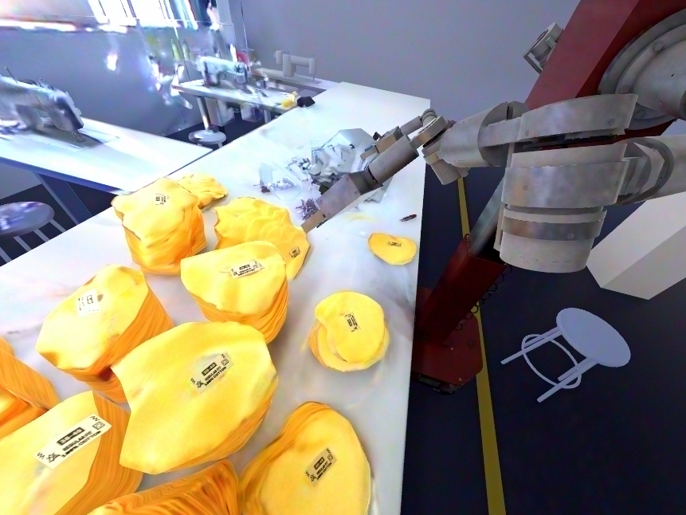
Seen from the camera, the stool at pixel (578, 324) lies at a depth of 1.124 m.
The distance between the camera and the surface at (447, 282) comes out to 0.931 m.
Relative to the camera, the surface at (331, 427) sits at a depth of 0.468 m.
